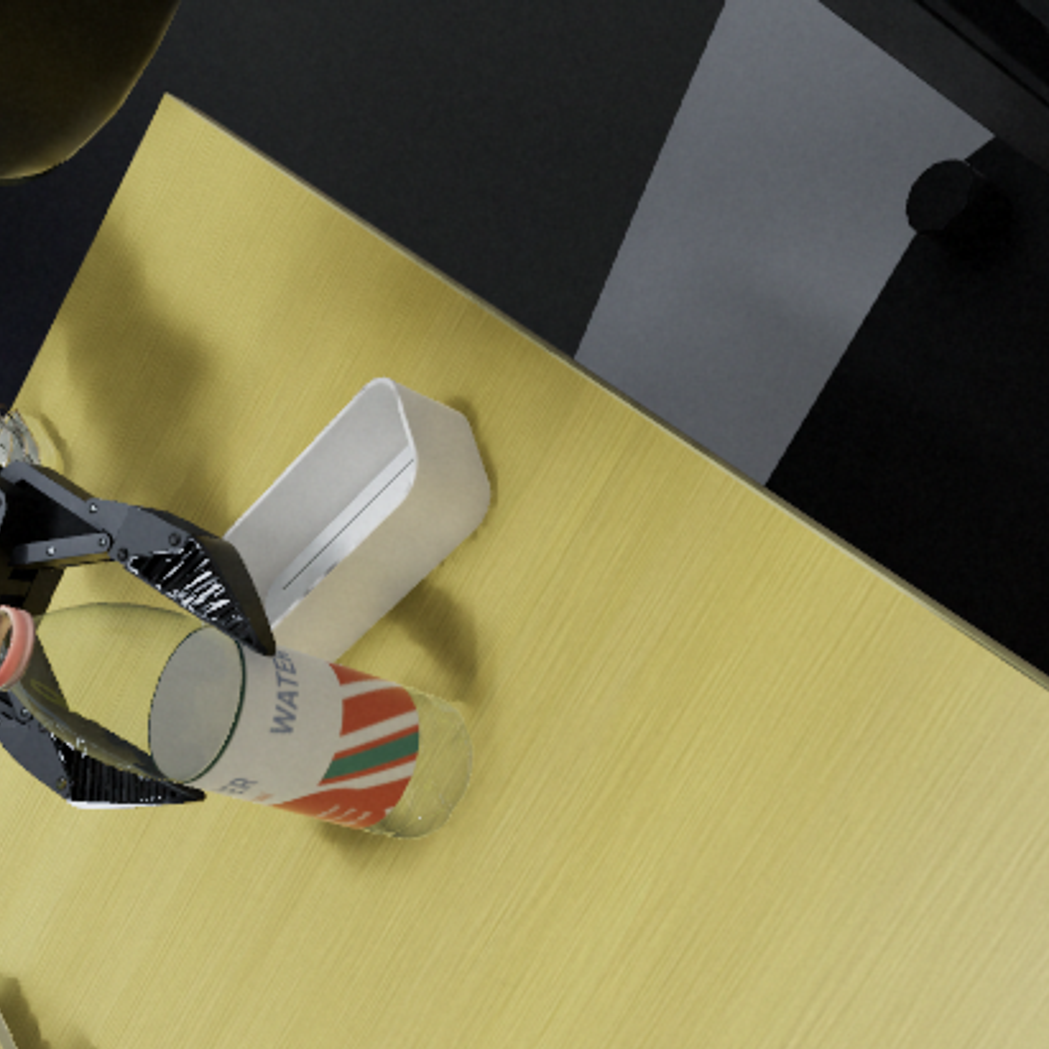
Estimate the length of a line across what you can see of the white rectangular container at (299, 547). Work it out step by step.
Physical size ≈ 8.6 cm
Edge pixels: (296, 456), (421, 581)
Size in pixels = √((421 − 296)² + (581 − 456)²) = 177 px
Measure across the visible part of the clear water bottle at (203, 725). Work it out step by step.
Physical size ≈ 6.0 cm
Edge pixels: (188, 785), (226, 635)
Size in pixels = √((226 − 188)² + (785 − 635)²) = 155 px
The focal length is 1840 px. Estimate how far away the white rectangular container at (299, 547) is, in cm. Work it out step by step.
Depth = focal length × physical size / size in pixels = 1840 × 8.6 / 177 = 89.4 cm
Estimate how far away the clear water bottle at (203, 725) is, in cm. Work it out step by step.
Depth = focal length × physical size / size in pixels = 1840 × 6.0 / 155 = 71.2 cm
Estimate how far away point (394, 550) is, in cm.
81.7
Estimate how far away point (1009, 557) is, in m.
1.147
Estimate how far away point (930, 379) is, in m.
1.230
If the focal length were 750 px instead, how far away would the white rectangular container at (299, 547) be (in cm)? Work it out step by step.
Depth = focal length × physical size / size in pixels = 750 × 8.6 / 177 = 36.4 cm
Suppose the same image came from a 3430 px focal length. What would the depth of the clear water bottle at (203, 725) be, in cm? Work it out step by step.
Depth = focal length × physical size / size in pixels = 3430 × 6.0 / 155 = 132.8 cm
